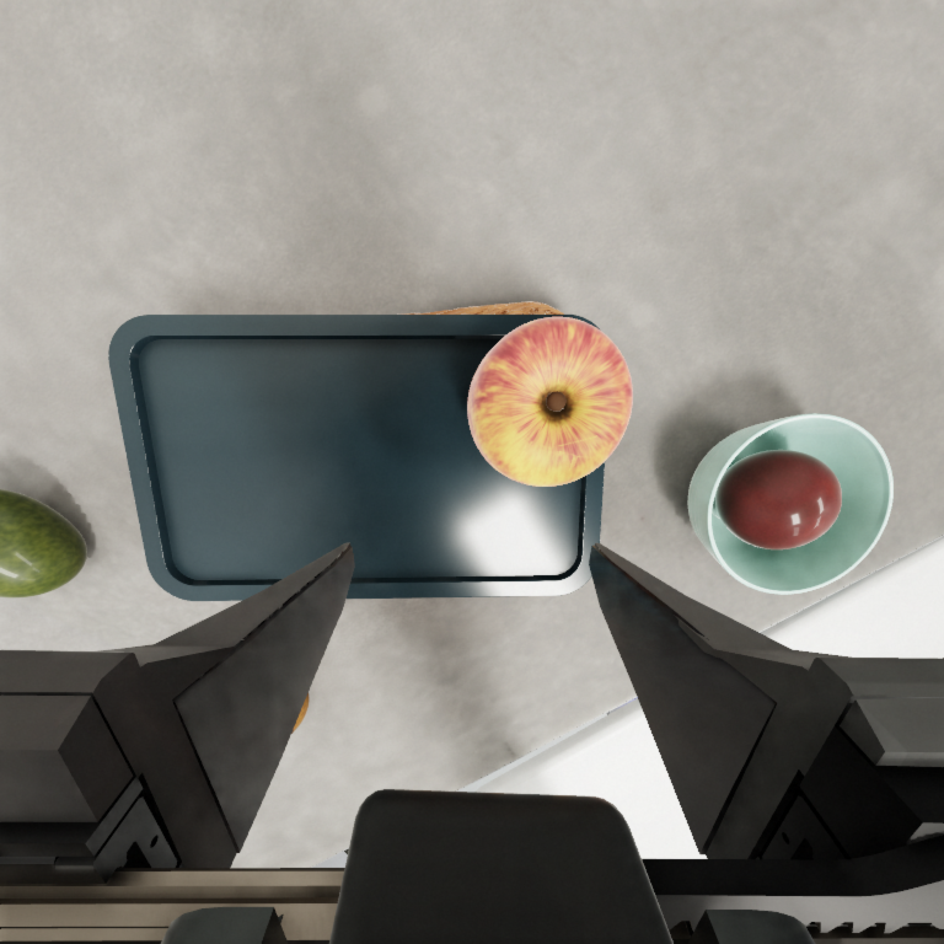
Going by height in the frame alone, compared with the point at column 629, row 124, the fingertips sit lower.
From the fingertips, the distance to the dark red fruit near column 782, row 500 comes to 21.4 cm.
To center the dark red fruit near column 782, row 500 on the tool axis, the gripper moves 19.3 cm right and 2.0 cm down.
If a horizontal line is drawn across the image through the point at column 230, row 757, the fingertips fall above it.
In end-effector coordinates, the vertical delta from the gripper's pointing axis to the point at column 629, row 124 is 20.9 cm up.
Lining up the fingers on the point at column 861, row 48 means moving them 26.0 cm right and 25.3 cm up.
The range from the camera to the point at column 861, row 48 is 23.7 cm.
